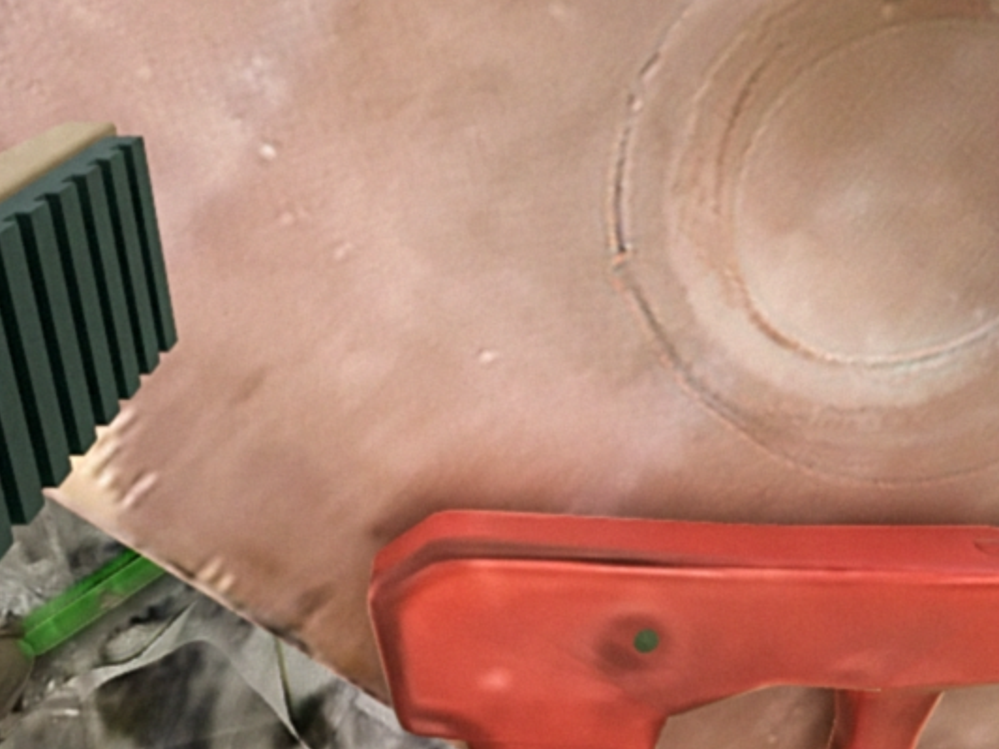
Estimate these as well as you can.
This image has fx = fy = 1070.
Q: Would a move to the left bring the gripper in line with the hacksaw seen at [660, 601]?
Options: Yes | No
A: No
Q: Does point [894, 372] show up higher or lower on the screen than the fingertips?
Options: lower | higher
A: lower
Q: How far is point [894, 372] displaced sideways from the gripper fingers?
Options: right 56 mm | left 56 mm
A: right 56 mm
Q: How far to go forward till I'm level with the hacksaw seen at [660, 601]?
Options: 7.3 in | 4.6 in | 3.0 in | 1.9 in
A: 1.9 in
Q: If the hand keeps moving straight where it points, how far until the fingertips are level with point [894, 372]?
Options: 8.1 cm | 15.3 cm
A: 8.1 cm
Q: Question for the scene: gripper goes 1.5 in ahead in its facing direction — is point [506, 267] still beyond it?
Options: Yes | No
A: Yes
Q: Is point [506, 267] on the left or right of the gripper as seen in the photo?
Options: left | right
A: left
